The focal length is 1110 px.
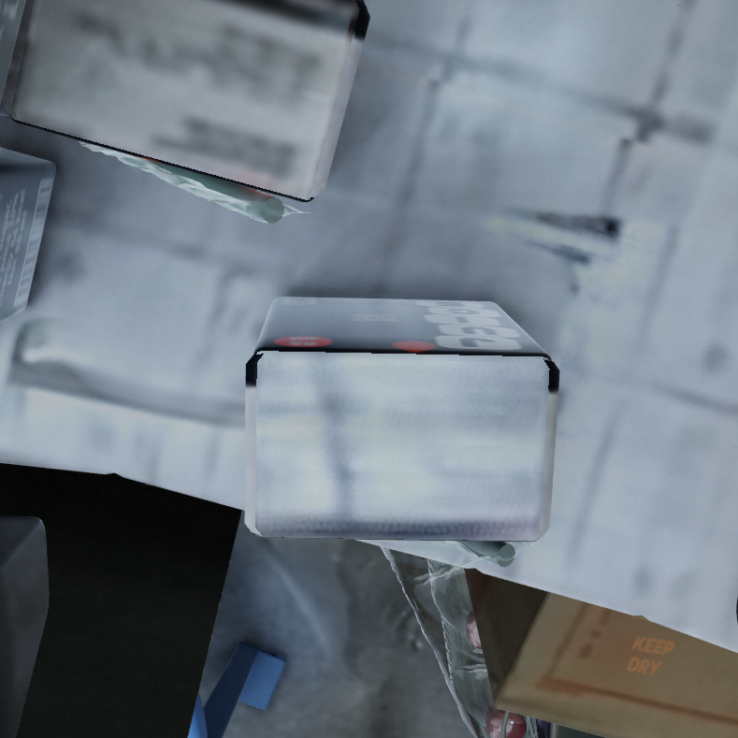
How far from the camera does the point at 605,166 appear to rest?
0.748ft

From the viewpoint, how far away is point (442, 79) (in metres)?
0.223

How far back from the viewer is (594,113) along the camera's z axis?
0.226 m

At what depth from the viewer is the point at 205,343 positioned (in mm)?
232

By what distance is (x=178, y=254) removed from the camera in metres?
0.229

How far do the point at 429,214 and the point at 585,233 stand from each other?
0.033 metres

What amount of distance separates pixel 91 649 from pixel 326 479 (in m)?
0.182

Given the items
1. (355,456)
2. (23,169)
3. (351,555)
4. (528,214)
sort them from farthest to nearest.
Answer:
(351,555) > (528,214) > (23,169) > (355,456)

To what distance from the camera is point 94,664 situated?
0.321m

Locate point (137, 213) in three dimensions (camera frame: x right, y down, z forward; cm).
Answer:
(-4.7, -3.2, 22.7)

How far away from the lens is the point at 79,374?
23.3 centimetres

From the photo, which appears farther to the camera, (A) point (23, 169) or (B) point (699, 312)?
(B) point (699, 312)

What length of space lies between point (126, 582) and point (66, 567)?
2.1 cm

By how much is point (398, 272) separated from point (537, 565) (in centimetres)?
7.2

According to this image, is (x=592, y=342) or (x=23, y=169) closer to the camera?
(x=23, y=169)

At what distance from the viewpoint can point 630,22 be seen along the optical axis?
222 mm

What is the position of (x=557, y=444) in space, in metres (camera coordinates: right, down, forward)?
(0.041, 0.016, 0.240)
